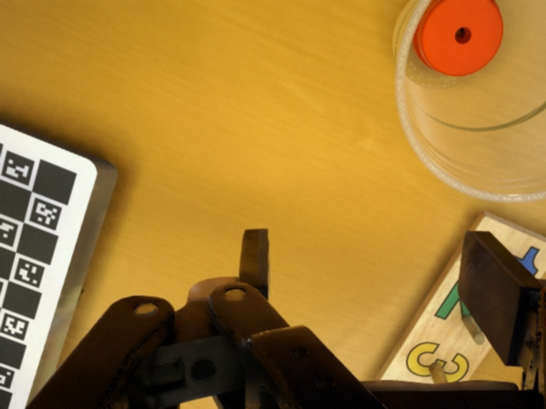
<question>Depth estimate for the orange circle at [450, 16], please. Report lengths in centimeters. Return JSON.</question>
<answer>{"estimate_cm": 25.3}</answer>
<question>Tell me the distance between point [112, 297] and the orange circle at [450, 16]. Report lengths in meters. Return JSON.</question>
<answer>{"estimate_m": 0.251}</answer>
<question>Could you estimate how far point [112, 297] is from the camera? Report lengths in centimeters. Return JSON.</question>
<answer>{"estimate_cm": 34.7}</answer>
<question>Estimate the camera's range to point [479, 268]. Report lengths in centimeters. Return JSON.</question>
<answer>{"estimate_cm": 15.1}</answer>
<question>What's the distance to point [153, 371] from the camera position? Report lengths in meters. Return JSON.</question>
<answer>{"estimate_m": 0.115}</answer>
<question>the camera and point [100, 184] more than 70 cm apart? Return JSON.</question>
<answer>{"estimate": false}</answer>
